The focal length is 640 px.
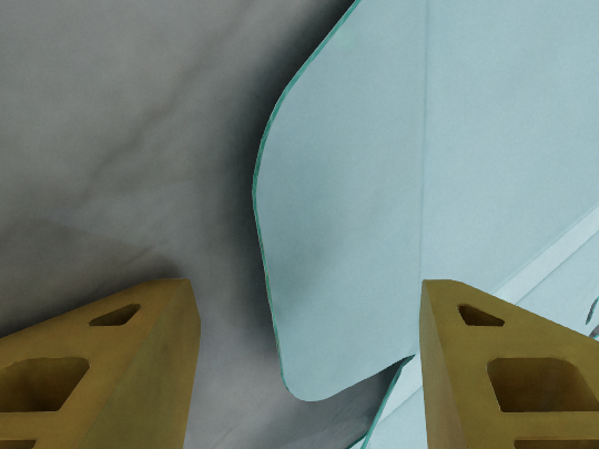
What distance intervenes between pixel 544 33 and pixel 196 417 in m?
0.099

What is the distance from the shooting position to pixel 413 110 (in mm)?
106

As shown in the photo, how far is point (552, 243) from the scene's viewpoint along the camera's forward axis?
17.7cm

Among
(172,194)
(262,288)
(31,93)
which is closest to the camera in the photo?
(31,93)

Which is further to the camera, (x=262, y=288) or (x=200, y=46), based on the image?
(x=262, y=288)

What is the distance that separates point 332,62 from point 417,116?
0.088 ft

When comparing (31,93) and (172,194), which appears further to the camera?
(172,194)

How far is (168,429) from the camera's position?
0.092 m

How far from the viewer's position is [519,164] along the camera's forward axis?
14.0 centimetres

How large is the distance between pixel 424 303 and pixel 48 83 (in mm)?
57

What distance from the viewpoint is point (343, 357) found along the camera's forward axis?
0.127 metres

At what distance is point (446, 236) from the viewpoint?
0.135 metres

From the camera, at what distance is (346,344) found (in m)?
0.125

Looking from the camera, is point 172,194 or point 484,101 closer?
point 172,194

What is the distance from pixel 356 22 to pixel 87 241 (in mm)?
46

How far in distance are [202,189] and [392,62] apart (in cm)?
3.4

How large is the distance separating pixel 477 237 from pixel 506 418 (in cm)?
8.4

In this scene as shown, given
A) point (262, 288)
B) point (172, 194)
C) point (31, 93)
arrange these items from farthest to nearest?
1. point (262, 288)
2. point (172, 194)
3. point (31, 93)

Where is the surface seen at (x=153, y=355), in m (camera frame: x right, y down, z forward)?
(-0.018, 0.016, 0.085)

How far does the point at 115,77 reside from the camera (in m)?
0.075

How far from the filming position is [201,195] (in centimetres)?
9.4

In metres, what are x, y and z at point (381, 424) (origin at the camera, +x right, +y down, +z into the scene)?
(0.023, 0.056, 0.185)

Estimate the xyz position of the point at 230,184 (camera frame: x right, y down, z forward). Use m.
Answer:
(-0.010, -0.006, 0.097)
